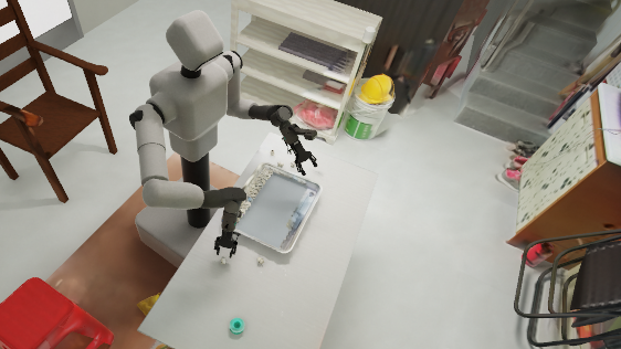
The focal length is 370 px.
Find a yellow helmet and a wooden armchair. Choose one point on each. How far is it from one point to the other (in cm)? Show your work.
Yellow helmet: pixel (378, 87), depth ~ 274.2 cm
Wooden armchair: pixel (55, 127), depth ~ 222.0 cm
Gap in the image plane ~ 210.4 cm
Depth gap = 274.2 - 222.0 = 52.2 cm
Total distance = sqrt(gap in the image plane**2 + depth gap**2) = sqrt(210.4**2 + 52.2**2) = 216.8 cm
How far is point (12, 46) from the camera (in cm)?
206.9
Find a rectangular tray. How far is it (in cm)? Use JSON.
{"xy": [285, 190], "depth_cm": 183.3}
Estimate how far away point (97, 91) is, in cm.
224.2
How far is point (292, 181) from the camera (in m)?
1.86
